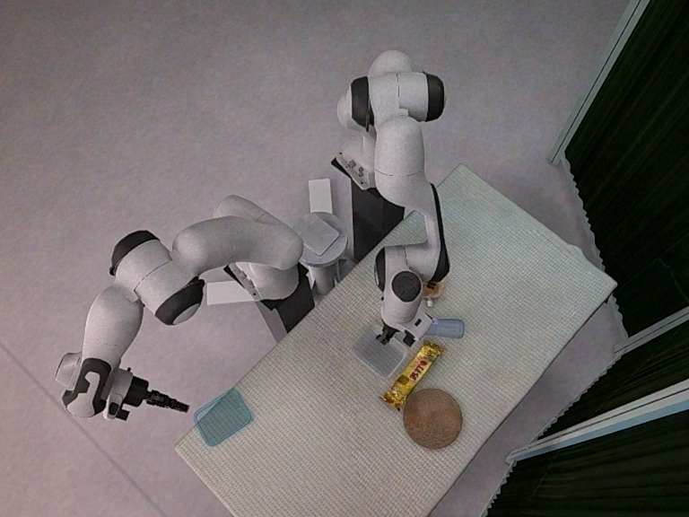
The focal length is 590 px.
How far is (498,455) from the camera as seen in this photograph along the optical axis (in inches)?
90.08

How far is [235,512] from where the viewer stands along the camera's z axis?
157.2 centimetres

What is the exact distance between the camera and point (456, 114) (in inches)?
113.98

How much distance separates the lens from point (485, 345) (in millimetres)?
1724

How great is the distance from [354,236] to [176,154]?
1.045m

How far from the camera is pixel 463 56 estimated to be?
3030 mm

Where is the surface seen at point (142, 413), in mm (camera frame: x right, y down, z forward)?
(-814, 622, 2390)

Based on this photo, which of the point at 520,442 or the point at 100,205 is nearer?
the point at 520,442

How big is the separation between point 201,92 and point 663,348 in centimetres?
234.4

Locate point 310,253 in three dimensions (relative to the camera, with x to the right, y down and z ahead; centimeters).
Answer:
(-11.8, -1.7, 209.1)

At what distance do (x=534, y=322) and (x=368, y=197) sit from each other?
67.2 cm

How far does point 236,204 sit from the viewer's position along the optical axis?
1.482 metres

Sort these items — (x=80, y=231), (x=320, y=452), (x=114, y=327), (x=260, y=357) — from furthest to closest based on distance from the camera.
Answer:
(x=80, y=231) > (x=260, y=357) > (x=320, y=452) > (x=114, y=327)

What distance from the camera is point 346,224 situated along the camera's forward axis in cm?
268.4

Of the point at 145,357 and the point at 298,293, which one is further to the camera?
the point at 145,357

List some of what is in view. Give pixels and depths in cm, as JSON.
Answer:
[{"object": "translucent plastic bottle", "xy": [441, 330], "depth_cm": 169.3}, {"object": "clear plastic container", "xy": [386, 364], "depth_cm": 171.0}, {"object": "translucent blue rounded rectangle", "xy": [235, 417], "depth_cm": 166.4}, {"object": "brown round coaster", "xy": [443, 414], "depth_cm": 164.7}, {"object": "yellow snack package", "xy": [414, 367], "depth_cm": 166.2}]

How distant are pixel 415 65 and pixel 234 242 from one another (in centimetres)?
204.1

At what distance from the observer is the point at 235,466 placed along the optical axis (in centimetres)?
161.7
